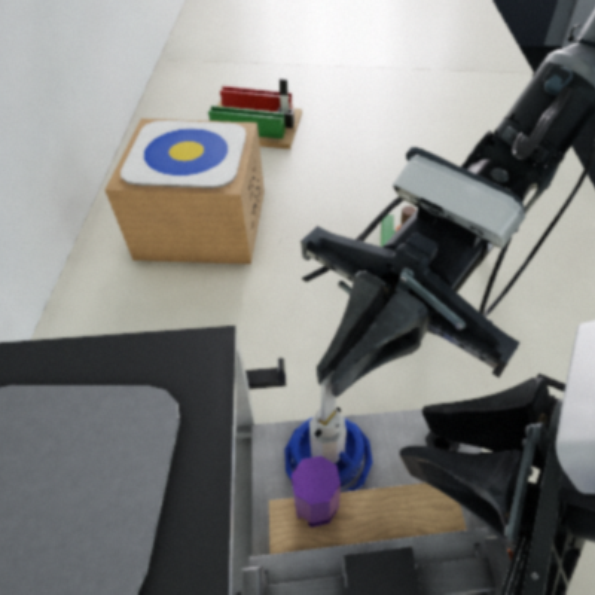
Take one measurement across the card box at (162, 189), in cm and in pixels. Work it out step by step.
Actual size ≈ 19.3 cm
Opposite edges: (105, 187), (264, 194)
Size in the image = sqrt((264 - 105)^2 + (194 - 187)^2) = 159 px
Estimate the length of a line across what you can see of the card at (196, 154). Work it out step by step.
Actual size ≈ 12.3 cm
Opposite edges: (129, 152), (240, 156)
Size in the image = sqrt((240 - 129)^2 + (156 - 152)^2) = 111 px
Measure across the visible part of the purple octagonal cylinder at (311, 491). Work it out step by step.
Actual size ≈ 2.7 cm
Opposite edges: (293, 494), (340, 488)
Size in the image = sqrt((340 - 293)^2 + (494 - 488)^2) = 47 px
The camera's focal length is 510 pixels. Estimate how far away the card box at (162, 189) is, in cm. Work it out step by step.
Distance = focal length * actual size / size in the image = 510 * 19.3 / 159 = 61.9 cm
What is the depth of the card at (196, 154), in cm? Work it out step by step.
Distance = focal length * actual size / size in the image = 510 * 12.3 / 111 = 56.5 cm
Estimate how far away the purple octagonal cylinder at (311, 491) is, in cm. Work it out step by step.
Distance = focal length * actual size / size in the image = 510 * 2.7 / 47 = 29.3 cm
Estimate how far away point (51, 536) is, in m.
0.248
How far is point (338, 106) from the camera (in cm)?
86.1
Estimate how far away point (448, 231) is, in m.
0.349
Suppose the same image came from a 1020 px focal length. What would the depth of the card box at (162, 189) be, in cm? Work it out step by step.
Distance = focal length * actual size / size in the image = 1020 * 19.3 / 159 = 123.8 cm
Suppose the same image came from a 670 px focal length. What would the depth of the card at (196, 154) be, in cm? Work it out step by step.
Distance = focal length * actual size / size in the image = 670 * 12.3 / 111 = 74.2 cm
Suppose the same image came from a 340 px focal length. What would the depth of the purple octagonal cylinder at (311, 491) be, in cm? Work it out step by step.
Distance = focal length * actual size / size in the image = 340 * 2.7 / 47 = 19.5 cm
